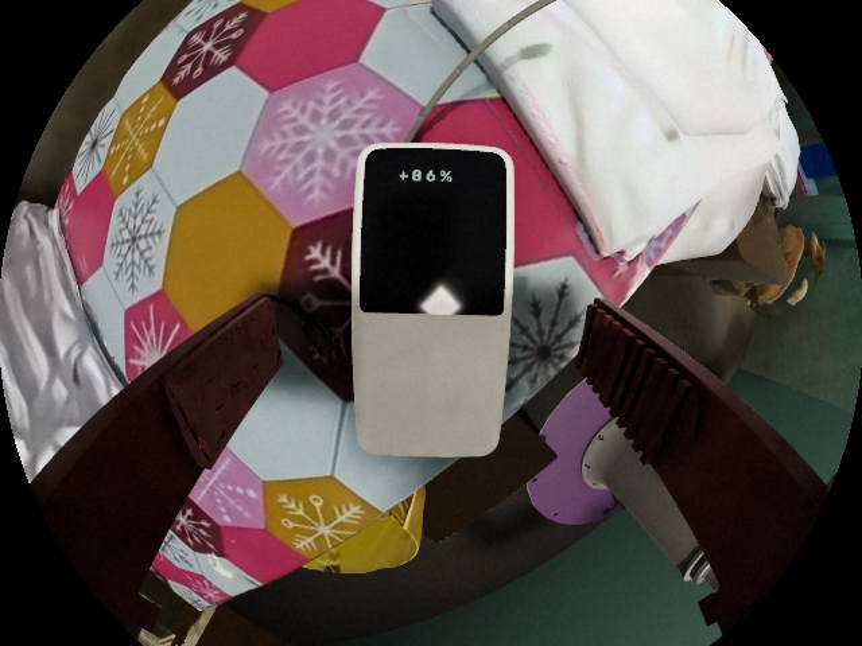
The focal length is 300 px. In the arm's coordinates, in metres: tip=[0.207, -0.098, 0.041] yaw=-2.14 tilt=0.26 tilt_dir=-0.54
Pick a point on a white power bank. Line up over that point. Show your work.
White power bank: at (408, 311)
Spot straight below the gripper: (430, 314)
Gap right in the picture: about -0.009 m
Gap up in the picture: about 0.000 m
Picture right, in the arm's axes = (cos(yaw), sin(yaw)) = (cos(-2.14), sin(-2.14)) = (-0.539, -0.842)
Picture up, in the arm's axes = (-sin(yaw), cos(yaw)) = (0.842, -0.539)
Move = gap right * picture right + gap up * picture up = -0.009 * (-0.539, -0.842) + 0.000 * (0.842, -0.539) = (0.005, 0.008) m
Goal = tip + move = (0.207, -0.098) + (0.005, 0.008) = (0.212, -0.090) m
Distance to move = sqrt(0.005^2 + 0.008^2) = 0.009 m
Already lined up (within 0.02 m)? 0.009 < 0.02, so yes
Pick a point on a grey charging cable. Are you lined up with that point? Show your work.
Grey charging cable: at (454, 73)
Spot straight below the gripper: (430, 314)
Gap right in the picture: about 0.008 m
Gap up in the picture: about 0.100 m
Picture right, in the arm's axes = (cos(yaw), sin(yaw)) = (cos(-2.14), sin(-2.14)) = (-0.539, -0.842)
Picture up, in the arm's axes = (-sin(yaw), cos(yaw)) = (0.842, -0.539)
Move = gap right * picture right + gap up * picture up = 0.008 * (-0.539, -0.842) + 0.100 * (0.842, -0.539) = (0.080, -0.061) m
Goal = tip + move = (0.207, -0.098) + (0.080, -0.061) = (0.287, -0.159) m
Distance to move = sqrt(0.080^2 + (-0.061)^2) = 0.101 m
Lined up (within 0.02 m)? 0.101 >= 0.02, so no
